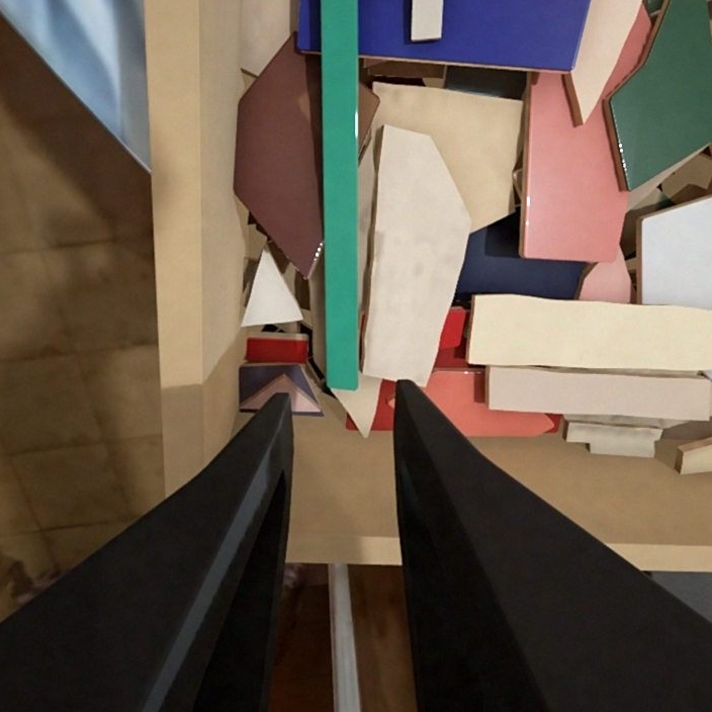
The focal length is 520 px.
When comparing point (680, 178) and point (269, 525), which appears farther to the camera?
point (680, 178)

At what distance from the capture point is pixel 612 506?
15.2cm

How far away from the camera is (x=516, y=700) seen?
0.036 m

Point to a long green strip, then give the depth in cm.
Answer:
(336, 245), 13.5 cm

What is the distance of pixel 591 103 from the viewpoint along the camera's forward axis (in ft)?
0.441

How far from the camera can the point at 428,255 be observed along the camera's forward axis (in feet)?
0.484

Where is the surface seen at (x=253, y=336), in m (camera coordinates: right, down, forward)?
(-0.033, -0.006, 0.163)

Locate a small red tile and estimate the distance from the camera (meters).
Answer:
(278,346), 0.166 meters

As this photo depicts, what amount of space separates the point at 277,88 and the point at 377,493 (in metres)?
0.111

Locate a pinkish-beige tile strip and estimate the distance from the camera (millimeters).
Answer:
(658, 399), 170 millimeters

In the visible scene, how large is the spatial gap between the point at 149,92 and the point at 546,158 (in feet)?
0.333

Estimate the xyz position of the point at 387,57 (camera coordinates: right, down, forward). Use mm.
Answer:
(8, -73, 126)

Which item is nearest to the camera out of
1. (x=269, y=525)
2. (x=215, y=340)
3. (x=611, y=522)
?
(x=269, y=525)

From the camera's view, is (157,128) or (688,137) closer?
(157,128)

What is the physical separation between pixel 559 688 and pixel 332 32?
0.129m

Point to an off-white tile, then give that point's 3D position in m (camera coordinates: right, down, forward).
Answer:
(426, 270), at (0.020, -0.025, 0.149)

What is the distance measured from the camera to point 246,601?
8.2 cm

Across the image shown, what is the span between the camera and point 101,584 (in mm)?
46

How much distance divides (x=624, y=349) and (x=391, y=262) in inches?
3.12

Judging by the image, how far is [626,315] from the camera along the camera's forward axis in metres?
0.161

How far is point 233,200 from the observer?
0.137m
